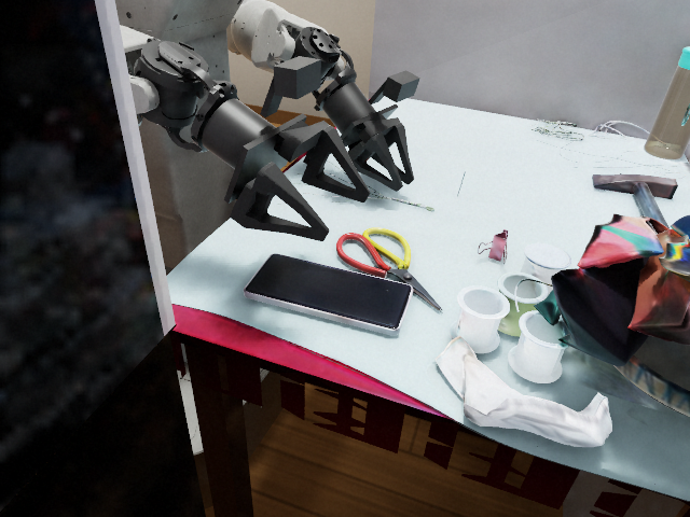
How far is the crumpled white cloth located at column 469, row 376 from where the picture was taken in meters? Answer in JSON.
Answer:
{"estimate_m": 0.450}
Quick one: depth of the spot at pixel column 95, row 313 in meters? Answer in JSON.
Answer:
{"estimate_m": 0.389}
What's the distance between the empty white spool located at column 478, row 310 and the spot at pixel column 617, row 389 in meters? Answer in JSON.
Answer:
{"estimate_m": 0.139}
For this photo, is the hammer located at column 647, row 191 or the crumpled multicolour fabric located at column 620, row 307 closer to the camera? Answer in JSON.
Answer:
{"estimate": "crumpled multicolour fabric"}
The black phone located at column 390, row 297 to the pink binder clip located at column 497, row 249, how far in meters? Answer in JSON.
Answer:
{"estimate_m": 0.163}
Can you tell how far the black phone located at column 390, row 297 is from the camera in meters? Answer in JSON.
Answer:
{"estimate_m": 0.535}
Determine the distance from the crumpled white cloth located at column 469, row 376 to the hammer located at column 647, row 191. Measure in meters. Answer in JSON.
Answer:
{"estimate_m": 0.488}
